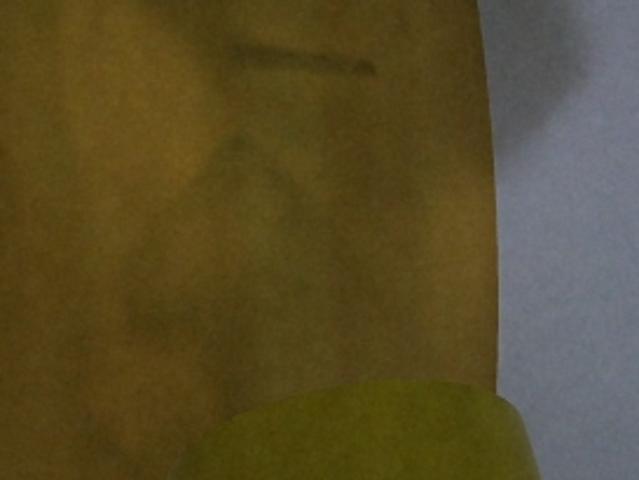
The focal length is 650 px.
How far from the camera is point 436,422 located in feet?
0.53

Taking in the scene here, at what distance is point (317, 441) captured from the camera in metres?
0.16

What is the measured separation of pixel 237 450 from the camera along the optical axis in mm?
164

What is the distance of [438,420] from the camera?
0.16 meters

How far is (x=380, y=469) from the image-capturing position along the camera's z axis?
149 mm

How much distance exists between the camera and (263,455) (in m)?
0.16

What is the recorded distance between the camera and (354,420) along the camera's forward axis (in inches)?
6.28

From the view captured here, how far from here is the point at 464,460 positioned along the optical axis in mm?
155

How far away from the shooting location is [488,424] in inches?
6.65
